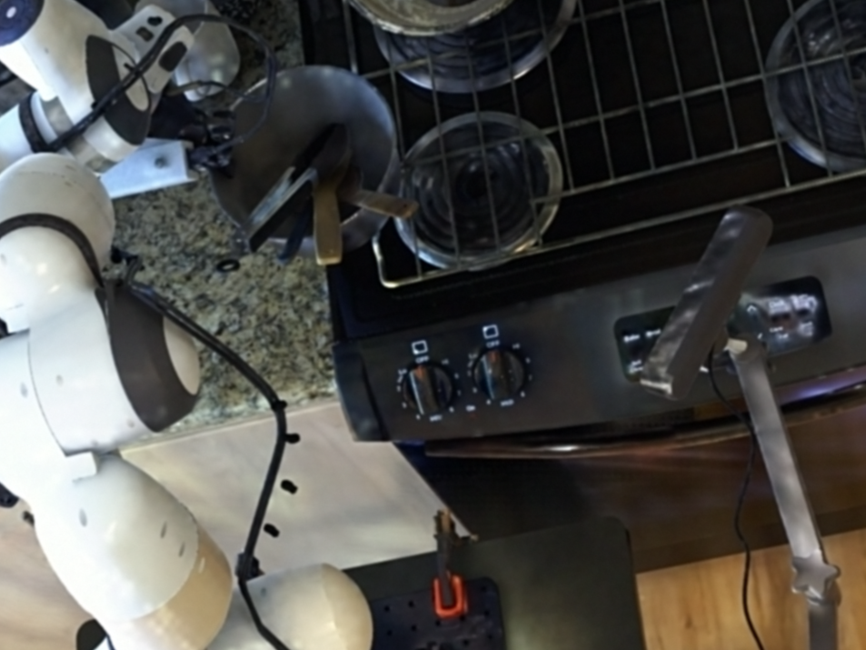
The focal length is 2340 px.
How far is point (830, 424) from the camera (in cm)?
262.5
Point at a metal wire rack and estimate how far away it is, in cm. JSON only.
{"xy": [712, 206], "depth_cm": 236.1}
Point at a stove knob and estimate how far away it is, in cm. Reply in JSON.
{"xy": [497, 365], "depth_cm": 236.3}
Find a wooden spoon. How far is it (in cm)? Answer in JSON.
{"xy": [332, 242], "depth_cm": 222.8}
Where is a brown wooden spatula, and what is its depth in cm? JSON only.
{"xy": [345, 189], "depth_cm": 235.6}
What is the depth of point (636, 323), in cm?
236.8
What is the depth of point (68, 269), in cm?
178.3
